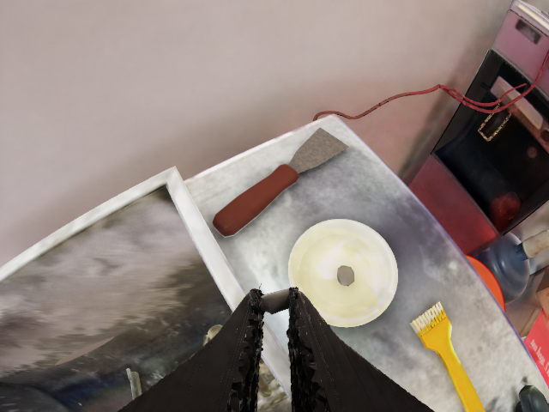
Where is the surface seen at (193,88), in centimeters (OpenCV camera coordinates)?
(-7.8, -11.3, 24.2)

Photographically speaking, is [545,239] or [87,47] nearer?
[87,47]

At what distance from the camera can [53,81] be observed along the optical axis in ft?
0.499

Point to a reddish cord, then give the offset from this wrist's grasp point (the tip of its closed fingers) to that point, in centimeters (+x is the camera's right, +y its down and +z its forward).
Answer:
[345, 116], offset (9.7, -15.7, 26.2)

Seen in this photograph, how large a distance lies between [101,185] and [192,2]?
0.206m

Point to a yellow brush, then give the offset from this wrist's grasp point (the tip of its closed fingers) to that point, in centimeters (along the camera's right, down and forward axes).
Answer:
(437, 325), offset (12.8, 6.0, 8.2)

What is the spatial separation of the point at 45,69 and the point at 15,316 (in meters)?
0.218

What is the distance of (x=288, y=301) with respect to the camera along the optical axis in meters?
0.088

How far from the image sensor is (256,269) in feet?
0.680

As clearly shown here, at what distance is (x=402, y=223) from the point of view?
0.229m

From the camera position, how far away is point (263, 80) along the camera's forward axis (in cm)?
28.0

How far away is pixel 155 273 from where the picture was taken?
0.263m

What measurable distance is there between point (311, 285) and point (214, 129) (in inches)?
7.86

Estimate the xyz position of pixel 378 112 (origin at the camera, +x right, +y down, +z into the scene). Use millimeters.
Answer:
(189, -171, 457)

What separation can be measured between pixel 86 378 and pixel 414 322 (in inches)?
21.43

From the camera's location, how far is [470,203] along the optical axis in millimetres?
596

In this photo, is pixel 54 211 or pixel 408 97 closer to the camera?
pixel 54 211

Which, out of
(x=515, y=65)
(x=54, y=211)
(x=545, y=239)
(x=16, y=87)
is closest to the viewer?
(x=16, y=87)

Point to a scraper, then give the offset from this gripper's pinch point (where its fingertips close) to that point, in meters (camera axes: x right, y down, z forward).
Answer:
(275,182), offset (0.001, -0.054, 0.138)

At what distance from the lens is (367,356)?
0.565 feet
